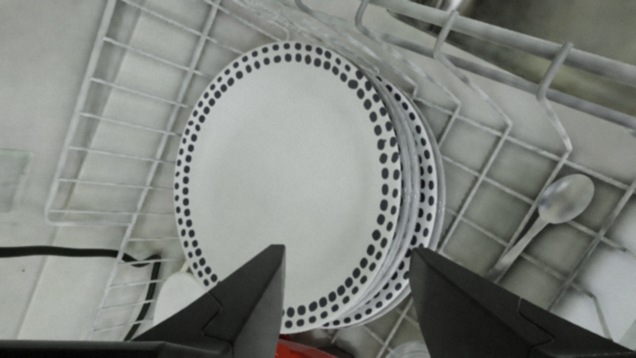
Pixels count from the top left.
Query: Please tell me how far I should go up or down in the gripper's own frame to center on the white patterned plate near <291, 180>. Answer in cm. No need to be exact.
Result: down: 6 cm
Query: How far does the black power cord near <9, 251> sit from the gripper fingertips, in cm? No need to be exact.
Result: roughly 37 cm
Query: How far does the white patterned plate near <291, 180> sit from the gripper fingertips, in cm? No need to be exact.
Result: roughly 25 cm
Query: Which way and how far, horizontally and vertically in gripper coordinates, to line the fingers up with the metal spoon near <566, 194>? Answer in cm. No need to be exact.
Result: right: 18 cm, down: 4 cm
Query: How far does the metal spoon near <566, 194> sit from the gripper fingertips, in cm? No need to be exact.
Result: roughly 25 cm
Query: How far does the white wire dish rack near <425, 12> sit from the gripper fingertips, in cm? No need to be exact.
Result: roughly 12 cm
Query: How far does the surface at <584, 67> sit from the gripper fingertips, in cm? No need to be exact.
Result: roughly 11 cm
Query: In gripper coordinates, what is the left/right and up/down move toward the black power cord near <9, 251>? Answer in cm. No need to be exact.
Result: left: 28 cm, down: 11 cm
